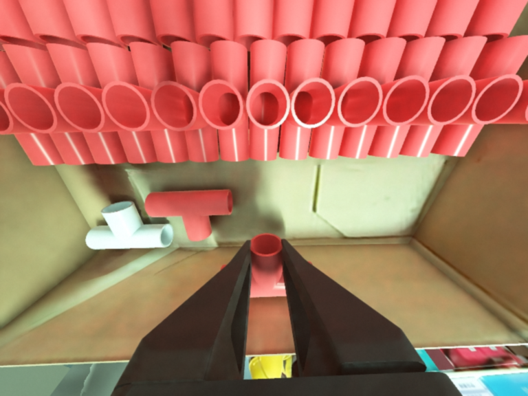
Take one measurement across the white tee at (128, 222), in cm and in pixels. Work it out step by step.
Physical span ≈ 4.7 cm
Opposite edges: (128, 200), (130, 248)
Apparent span = √((130 - 128)² + (248 - 200)²) = 48 px
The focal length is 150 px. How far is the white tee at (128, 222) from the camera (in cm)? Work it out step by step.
Distance = focal length · physical span / apparent span = 150 · 4.7 / 48 = 14.7 cm
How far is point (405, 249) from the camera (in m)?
0.179
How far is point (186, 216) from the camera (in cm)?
13.9
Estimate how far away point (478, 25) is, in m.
0.091
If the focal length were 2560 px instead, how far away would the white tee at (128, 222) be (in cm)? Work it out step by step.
Distance = focal length · physical span / apparent span = 2560 · 4.7 / 48 = 250.7 cm
